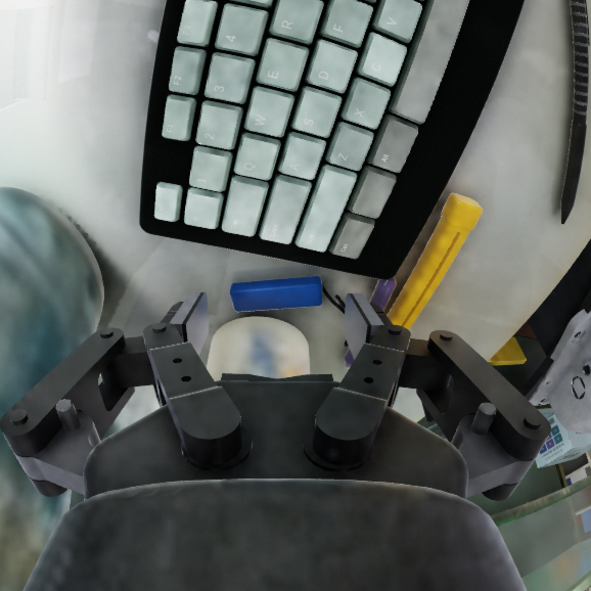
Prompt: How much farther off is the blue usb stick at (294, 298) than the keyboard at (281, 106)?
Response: Close to 2.9 inches.

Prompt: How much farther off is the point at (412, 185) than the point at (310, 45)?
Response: Close to 1.6 inches.

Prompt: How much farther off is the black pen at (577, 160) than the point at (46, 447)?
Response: Close to 2.3 inches.

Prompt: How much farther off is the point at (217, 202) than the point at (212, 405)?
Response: Close to 2.4 inches.

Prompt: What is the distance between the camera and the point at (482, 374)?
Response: 3.4 inches.

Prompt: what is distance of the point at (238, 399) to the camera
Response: Estimated at 3.1 inches.

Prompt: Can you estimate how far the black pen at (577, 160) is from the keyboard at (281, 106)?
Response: About 6.0 inches, straight-line.

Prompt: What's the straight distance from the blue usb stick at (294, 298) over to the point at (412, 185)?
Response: I get 3.2 inches.

